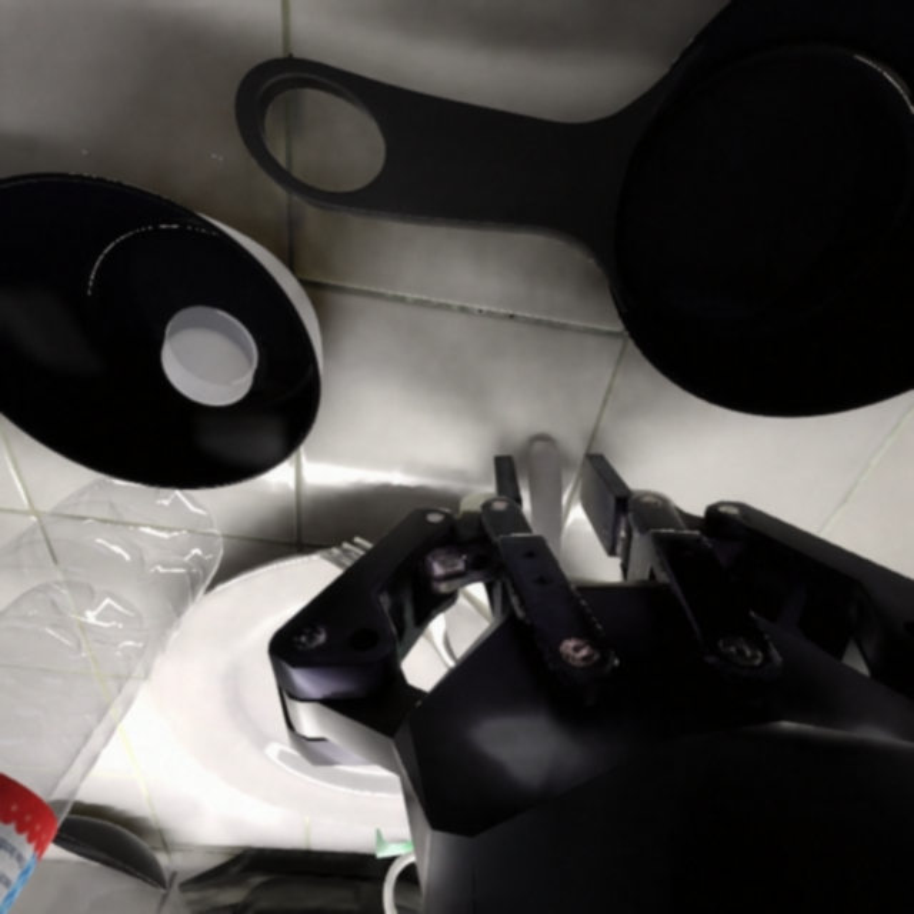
Input: What distance is the black spoon at pixel column 114, row 847 from the robot's fingertips?
Output: ~40.0 cm
Input: The gripper needs to line up with the spot at column 114, row 856; what side-to-side move does that take?
Output: 26.9 cm left
Input: Quick one: depth of the spot at column 326, row 906?
Output: ~32.6 cm
